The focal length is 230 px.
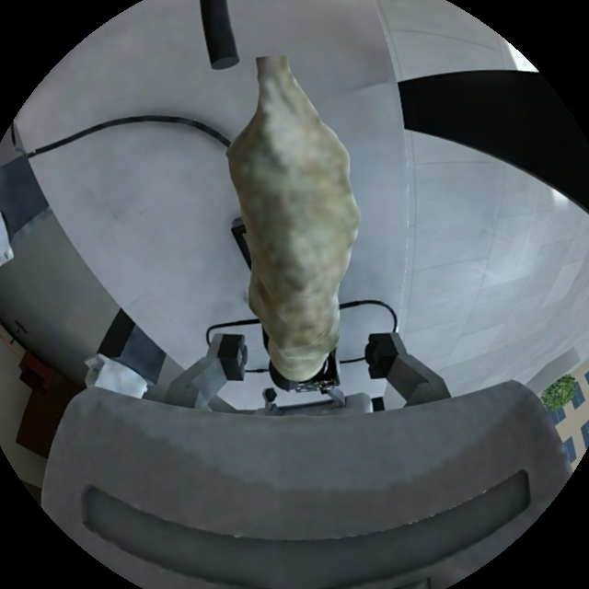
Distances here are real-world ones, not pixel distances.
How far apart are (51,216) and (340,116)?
1.82 metres

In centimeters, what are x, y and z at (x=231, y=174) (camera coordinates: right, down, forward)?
(-1.4, -2.8, 4.6)

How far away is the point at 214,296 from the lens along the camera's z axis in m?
0.27

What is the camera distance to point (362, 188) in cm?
17.6

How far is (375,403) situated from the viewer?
1.28m

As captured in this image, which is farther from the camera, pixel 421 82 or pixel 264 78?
pixel 421 82

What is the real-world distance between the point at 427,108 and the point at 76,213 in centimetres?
37.2

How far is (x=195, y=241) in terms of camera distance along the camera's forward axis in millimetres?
212

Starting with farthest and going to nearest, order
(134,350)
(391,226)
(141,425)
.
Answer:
(134,350) → (391,226) → (141,425)

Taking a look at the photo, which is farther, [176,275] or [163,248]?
[176,275]

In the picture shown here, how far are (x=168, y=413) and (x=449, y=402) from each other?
0.313 ft

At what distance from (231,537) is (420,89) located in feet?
0.86

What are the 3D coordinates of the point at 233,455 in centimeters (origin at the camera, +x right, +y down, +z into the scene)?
(-1.7, 4.4, 5.1)

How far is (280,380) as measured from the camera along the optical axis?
17.9 cm

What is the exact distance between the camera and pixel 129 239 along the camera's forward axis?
0.20m

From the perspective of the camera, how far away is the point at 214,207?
0.618ft

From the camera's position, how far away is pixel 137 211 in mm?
183
